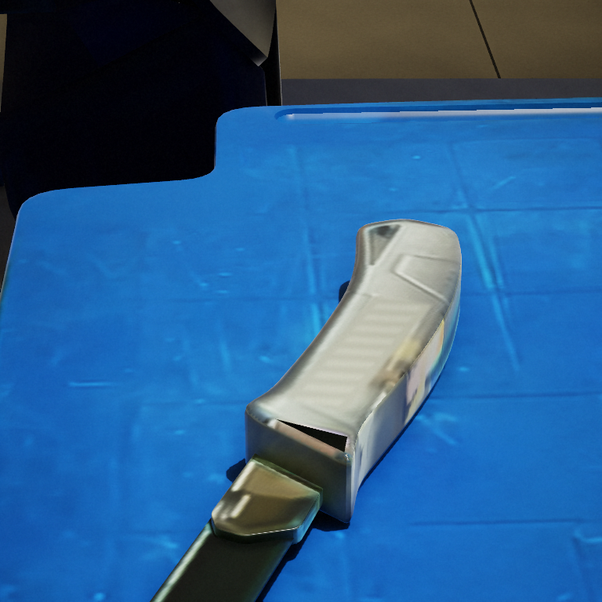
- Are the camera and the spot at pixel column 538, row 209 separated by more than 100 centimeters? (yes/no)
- No.
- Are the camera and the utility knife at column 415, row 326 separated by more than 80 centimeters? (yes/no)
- No.
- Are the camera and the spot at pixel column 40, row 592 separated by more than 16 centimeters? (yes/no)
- Yes.
